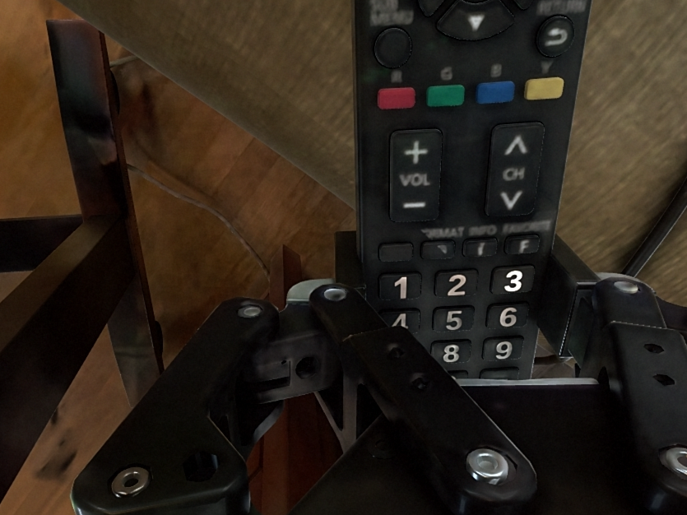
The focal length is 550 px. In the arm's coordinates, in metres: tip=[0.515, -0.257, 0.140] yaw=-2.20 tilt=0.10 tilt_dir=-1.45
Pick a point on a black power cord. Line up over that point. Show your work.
Black power cord: at (684, 194)
Spot straight below the gripper: (383, 180)
Offset right in the picture ≈ 0.115 m
Offset up in the picture ≈ 0.001 m
Picture right, in the arm's axes = (cos(yaw), sin(yaw)) = (cos(-2.20), sin(-2.20)) = (-0.589, -0.808)
Picture up, in the arm's axes = (-sin(yaw), cos(yaw)) = (0.808, -0.589)
Move = offset right × picture right + offset up × picture up = 0.115 × (-0.589, -0.808) + 0.001 × (0.808, -0.589) = (-0.067, -0.094) m
New position = tip + move = (0.515, -0.257) + (-0.067, -0.094) = (0.448, -0.351) m
Distance to move = √((-0.067)² + (-0.094)²) = 0.115 m
Lined up before the move (within 0.02 m)? 0.115 ≥ 0.02, so no
